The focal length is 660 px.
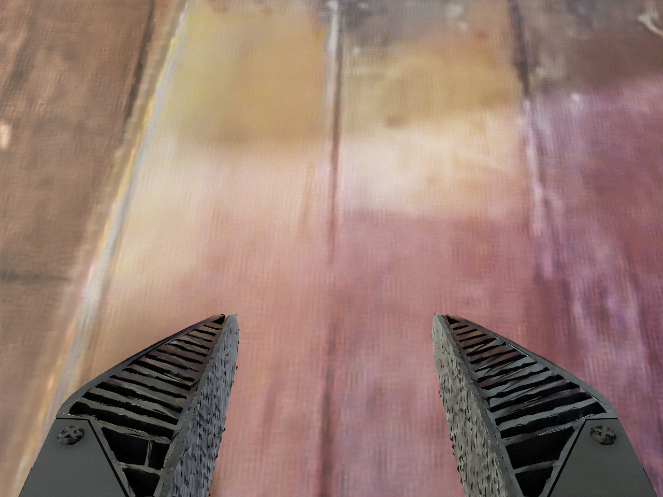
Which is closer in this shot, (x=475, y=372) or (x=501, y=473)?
(x=501, y=473)

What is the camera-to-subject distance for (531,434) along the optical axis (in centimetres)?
12.3

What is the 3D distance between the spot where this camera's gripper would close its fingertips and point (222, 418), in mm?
41

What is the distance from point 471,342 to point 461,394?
1.5 cm

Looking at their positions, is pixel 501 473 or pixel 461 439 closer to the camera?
pixel 501 473

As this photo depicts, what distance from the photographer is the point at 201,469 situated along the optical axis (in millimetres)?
136

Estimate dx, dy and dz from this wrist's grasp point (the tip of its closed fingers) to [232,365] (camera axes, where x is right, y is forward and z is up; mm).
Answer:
(-26, -11, -10)

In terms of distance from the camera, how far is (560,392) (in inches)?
5.26

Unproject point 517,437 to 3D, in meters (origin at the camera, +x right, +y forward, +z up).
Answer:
(0.035, 0.122, -0.035)

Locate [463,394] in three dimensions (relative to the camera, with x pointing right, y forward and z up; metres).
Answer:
(0.028, 0.141, -0.031)

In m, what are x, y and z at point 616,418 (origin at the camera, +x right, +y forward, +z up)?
(0.055, 0.127, -0.033)

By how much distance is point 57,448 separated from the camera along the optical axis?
120 millimetres

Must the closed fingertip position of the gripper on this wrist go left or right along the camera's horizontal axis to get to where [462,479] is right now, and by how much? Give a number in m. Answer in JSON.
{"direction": "right", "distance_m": 0.028}

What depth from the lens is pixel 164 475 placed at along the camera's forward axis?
115mm

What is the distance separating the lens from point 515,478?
0.373ft

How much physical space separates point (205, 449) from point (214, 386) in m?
0.013

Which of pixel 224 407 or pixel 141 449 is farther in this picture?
pixel 224 407

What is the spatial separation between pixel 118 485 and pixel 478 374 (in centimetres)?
7.5

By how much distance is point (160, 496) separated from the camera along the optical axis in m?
0.110

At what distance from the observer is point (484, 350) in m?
0.151

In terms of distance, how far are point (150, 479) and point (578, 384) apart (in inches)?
3.42

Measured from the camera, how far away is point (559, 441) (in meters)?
0.126
